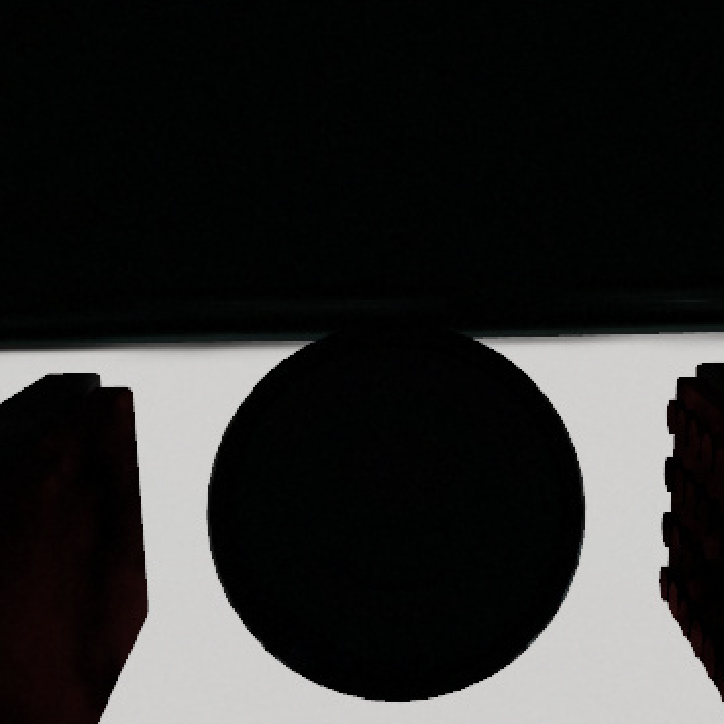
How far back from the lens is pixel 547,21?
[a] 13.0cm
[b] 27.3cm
a
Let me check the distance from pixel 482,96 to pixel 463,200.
1.1cm
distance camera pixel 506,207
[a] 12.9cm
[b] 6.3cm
a
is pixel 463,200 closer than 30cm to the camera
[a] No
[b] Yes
b
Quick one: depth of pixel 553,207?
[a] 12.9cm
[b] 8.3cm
a
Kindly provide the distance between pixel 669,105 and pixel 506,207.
2.0cm
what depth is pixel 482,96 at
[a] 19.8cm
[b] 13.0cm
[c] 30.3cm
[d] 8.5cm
b
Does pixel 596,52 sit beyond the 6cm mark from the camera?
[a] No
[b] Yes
b
